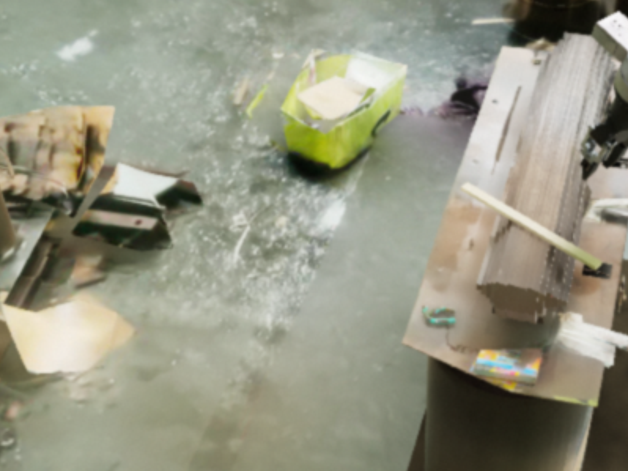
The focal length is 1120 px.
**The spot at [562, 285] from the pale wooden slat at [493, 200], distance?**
0.16 m

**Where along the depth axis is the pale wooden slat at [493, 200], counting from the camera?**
1.63 m

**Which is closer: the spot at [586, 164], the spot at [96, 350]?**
the spot at [586, 164]

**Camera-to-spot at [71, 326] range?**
2.35 m

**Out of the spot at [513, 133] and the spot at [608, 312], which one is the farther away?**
the spot at [513, 133]

